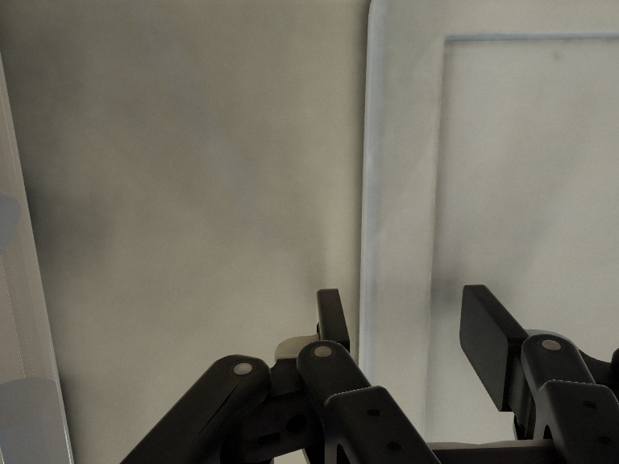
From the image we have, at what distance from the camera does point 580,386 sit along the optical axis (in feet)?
0.324

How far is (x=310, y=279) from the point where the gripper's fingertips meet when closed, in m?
0.034

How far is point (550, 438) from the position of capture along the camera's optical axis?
10.0 cm

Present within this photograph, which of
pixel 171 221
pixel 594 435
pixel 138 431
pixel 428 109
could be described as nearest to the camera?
pixel 594 435

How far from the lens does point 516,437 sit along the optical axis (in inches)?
4.99

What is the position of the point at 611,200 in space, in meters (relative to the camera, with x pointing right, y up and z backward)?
(0.100, 0.010, -0.174)

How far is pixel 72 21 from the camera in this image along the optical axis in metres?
0.158

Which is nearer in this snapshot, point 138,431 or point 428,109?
point 428,109

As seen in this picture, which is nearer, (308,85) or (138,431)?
(308,85)

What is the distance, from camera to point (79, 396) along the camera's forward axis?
0.648 feet

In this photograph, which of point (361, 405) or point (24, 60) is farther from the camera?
point (24, 60)

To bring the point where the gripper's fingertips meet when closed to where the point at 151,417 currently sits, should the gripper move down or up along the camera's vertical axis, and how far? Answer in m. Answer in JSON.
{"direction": "down", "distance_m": 0.046}

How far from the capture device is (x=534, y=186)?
0.171 m

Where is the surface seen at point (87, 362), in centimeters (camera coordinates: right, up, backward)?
(-8.2, -4.8, -19.3)

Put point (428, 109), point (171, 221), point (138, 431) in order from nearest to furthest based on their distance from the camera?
point (428, 109) < point (171, 221) < point (138, 431)

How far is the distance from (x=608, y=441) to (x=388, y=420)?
0.035 metres

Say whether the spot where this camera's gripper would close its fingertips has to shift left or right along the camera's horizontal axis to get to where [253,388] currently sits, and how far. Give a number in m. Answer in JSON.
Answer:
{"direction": "left", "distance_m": 0.040}

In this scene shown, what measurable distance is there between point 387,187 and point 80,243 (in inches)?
4.15

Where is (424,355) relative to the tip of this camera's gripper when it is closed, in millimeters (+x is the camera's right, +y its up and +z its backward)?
(11, -17, -12)

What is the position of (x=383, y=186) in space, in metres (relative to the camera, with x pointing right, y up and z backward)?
(0.023, 0.014, -0.163)

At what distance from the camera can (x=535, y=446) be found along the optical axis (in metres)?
0.094

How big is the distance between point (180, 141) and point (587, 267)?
5.67 inches

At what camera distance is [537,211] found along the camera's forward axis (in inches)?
6.84

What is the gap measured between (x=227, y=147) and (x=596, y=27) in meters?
0.116

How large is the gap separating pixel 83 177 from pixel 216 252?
0.050 metres

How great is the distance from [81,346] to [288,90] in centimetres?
11.8

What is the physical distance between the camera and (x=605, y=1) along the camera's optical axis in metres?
0.150
